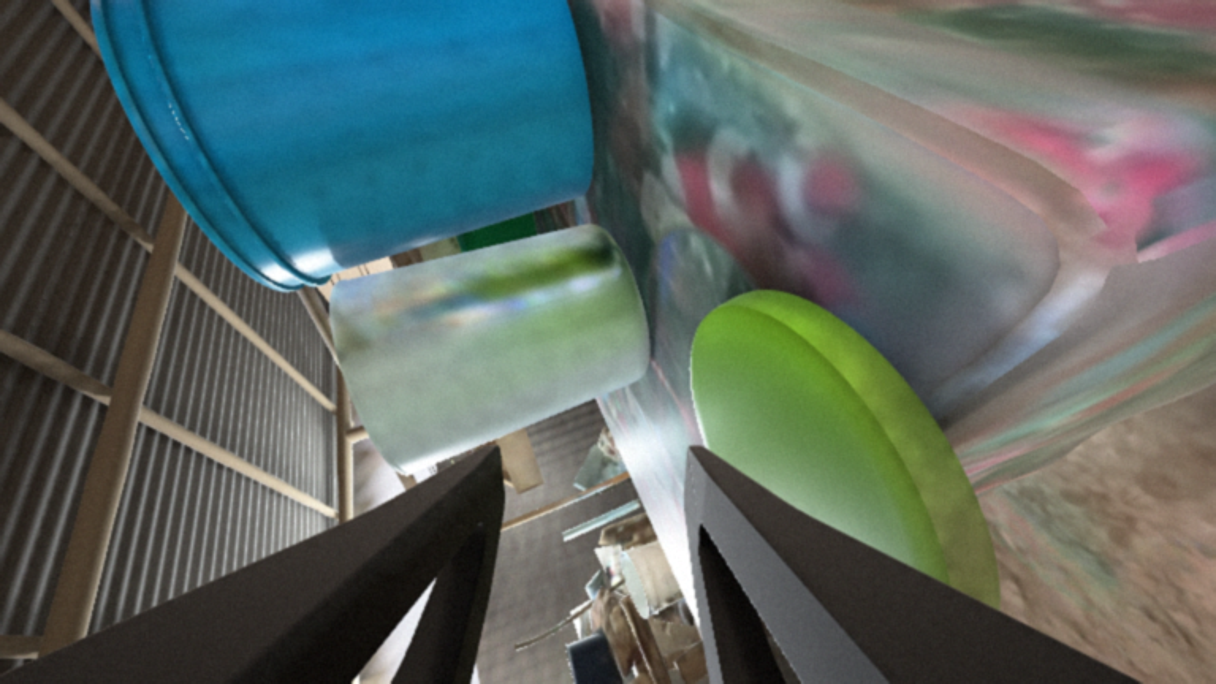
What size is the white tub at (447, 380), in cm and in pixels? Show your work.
Physical span ≈ 17.2 cm
Opposite edges: (346, 387), (638, 290)
Span in pixels = √((638 - 346)² + (387 - 290)²) = 308 px
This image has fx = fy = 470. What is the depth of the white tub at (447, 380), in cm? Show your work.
Depth = focal length × physical span / span in pixels = 470 × 17.2 / 308 = 26.2 cm
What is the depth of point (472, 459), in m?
0.078
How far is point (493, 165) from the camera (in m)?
0.274
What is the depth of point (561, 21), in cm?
25.5
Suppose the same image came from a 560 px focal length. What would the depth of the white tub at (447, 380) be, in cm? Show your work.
Depth = focal length × physical span / span in pixels = 560 × 17.2 / 308 = 31.3 cm
